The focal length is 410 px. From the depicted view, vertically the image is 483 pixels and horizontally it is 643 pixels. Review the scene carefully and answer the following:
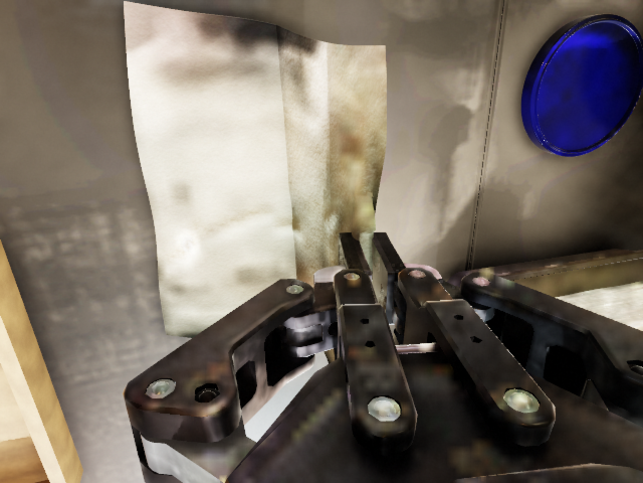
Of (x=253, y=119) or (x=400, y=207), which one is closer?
(x=253, y=119)

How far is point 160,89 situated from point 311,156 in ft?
0.28

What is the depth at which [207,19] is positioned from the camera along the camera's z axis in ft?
0.66

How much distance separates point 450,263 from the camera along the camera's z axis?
1.007ft

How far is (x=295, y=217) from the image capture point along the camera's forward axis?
24.5 centimetres

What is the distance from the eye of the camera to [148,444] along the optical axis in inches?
3.30

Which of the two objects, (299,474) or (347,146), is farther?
(347,146)

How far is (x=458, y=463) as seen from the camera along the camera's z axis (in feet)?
0.23

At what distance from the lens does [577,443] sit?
0.07 m

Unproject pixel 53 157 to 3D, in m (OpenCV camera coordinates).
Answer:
(-0.136, -0.043, 0.208)

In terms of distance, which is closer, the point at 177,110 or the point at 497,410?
the point at 497,410

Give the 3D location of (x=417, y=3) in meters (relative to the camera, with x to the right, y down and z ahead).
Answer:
(0.054, -0.133, 0.228)

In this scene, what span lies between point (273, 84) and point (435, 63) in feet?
0.33

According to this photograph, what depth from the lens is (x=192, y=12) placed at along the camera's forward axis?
19.8 centimetres

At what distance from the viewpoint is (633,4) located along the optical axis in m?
0.27

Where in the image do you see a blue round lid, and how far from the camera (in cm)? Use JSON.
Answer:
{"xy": [595, 100], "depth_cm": 27.4}

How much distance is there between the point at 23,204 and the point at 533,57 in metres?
0.31

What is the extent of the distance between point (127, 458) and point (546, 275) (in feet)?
1.09
